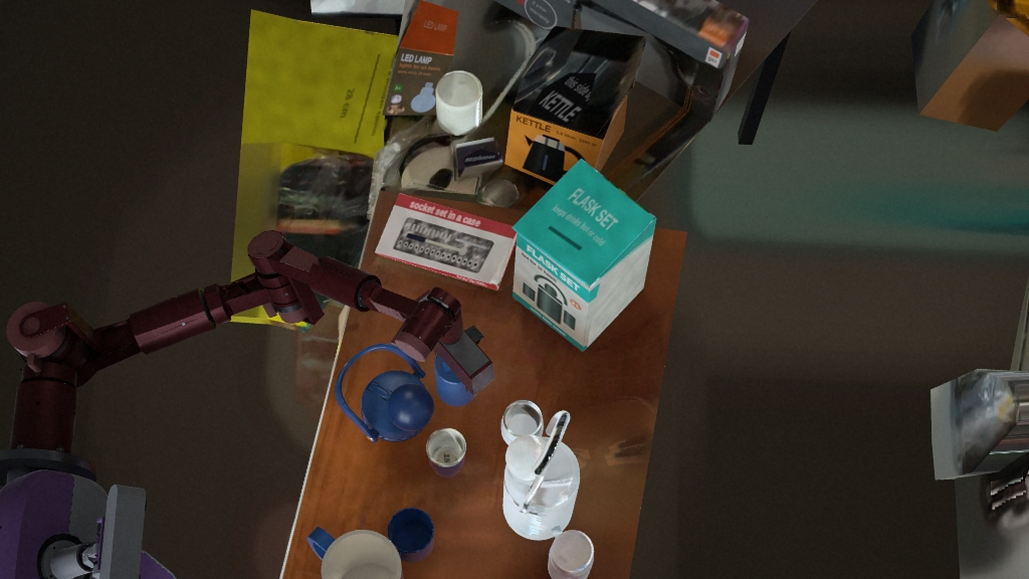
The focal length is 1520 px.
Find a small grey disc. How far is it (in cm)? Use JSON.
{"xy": [507, 190], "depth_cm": 293.0}
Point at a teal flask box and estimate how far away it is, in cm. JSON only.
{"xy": [586, 282], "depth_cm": 253.8}
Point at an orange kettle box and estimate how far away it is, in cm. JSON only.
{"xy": [585, 98], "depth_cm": 280.5}
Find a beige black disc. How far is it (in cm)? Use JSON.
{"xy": [431, 159], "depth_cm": 295.2}
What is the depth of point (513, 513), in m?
2.537
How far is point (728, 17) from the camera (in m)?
2.822
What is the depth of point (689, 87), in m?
2.957
